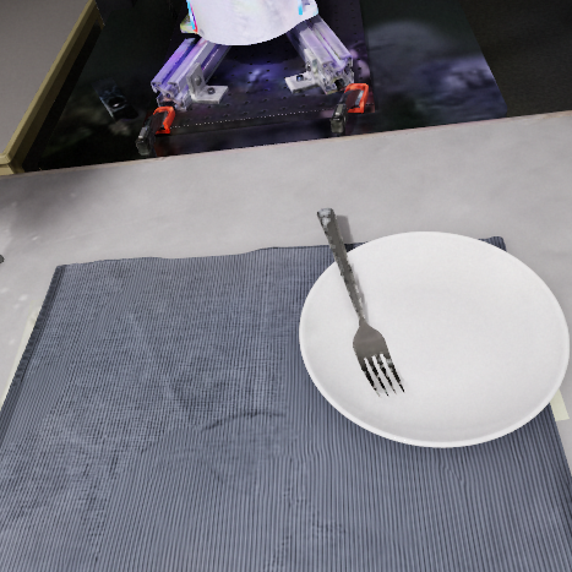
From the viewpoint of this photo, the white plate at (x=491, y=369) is 0.43m away.
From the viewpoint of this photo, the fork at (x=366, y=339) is 0.46m away.
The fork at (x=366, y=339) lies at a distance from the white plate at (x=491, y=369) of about 0.09m.
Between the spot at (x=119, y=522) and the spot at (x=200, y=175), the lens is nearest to the spot at (x=119, y=522).
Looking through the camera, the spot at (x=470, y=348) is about 0.44m away.
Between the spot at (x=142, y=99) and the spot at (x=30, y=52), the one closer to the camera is the spot at (x=142, y=99).
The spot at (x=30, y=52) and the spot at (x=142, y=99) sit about 1.09m from each other.
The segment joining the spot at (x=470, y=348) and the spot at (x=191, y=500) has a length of 0.23m.
